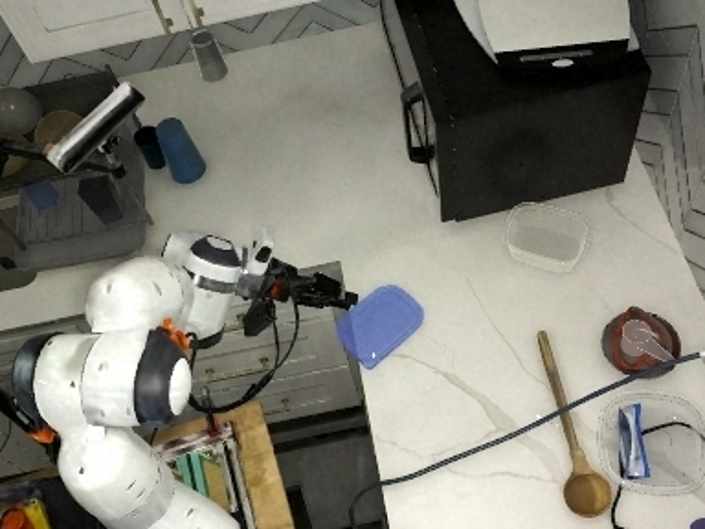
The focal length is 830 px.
camera depth of the clear plastic container at (540, 226) (m)	1.61
the blue plastic lid at (364, 327) observed depth (m)	1.55
camera-nearest of the surface at (300, 213) and the black microwave at (570, 114)	black microwave at (570, 114)
